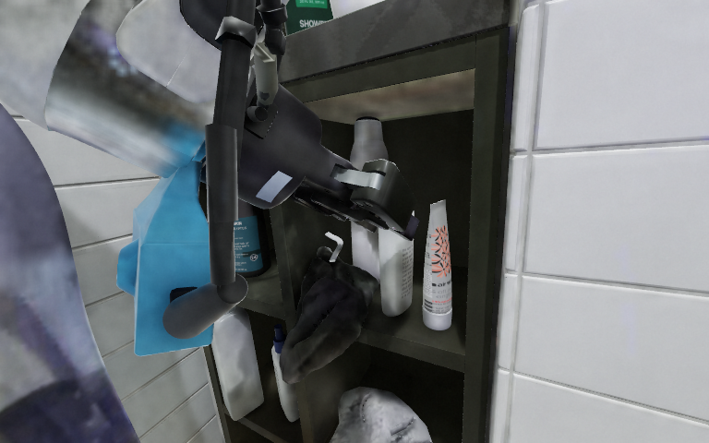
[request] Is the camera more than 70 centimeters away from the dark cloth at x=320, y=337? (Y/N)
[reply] N.
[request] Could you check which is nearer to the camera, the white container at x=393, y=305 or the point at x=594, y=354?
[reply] The point at x=594, y=354.
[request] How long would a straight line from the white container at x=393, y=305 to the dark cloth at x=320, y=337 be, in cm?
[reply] 8.4 centimeters.
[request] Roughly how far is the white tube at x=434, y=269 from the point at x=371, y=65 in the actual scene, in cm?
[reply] 18.6 centimeters.
